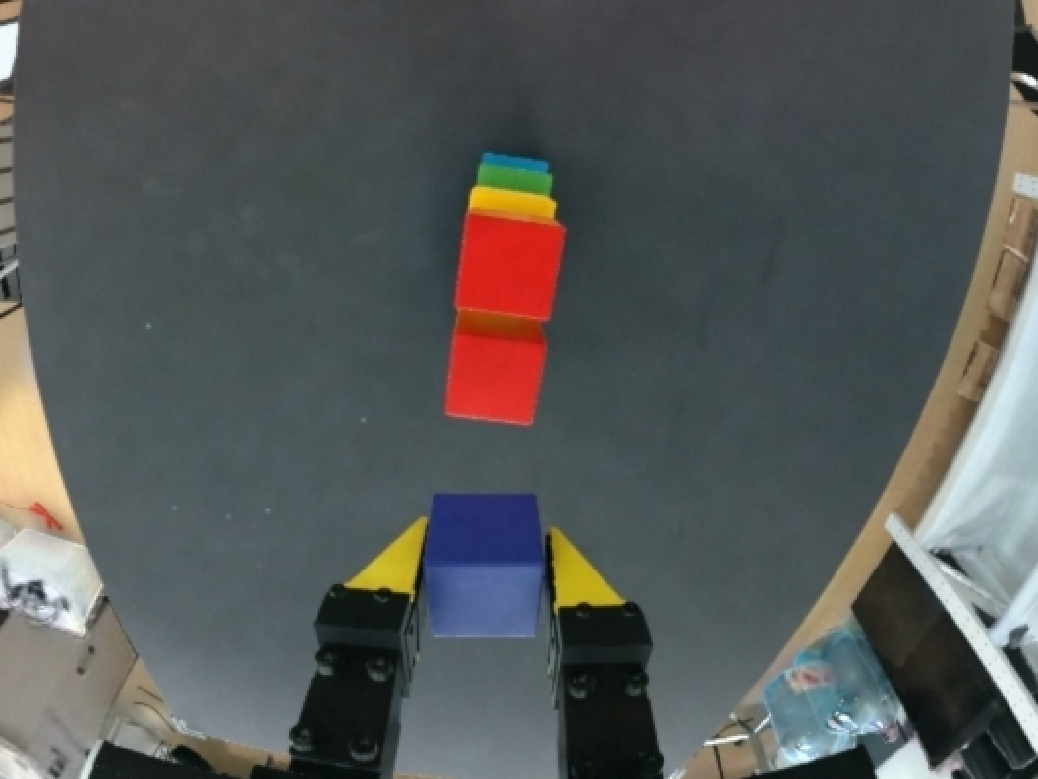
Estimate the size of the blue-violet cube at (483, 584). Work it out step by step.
Real span ≈ 4.0 cm
Edge pixels: (483, 494), (483, 636)
Apparent span = 636 - 494 = 142 px
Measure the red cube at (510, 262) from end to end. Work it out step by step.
Real span ≈ 3.0 cm
Edge pixels: (460, 256), (558, 269)
Apparent span = sqrt((558 - 460)^2 + (269 - 256)^2) = 99 px
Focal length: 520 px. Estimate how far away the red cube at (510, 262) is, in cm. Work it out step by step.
Depth = focal length * real span / apparent span = 520 * 3.0 / 99 = 15.8 cm
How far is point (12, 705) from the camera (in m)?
1.026
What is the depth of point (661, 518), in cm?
35.2
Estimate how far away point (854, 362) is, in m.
0.292
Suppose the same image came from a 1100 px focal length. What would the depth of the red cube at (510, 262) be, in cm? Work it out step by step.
Depth = focal length * real span / apparent span = 1100 * 3.0 / 99 = 33.3 cm
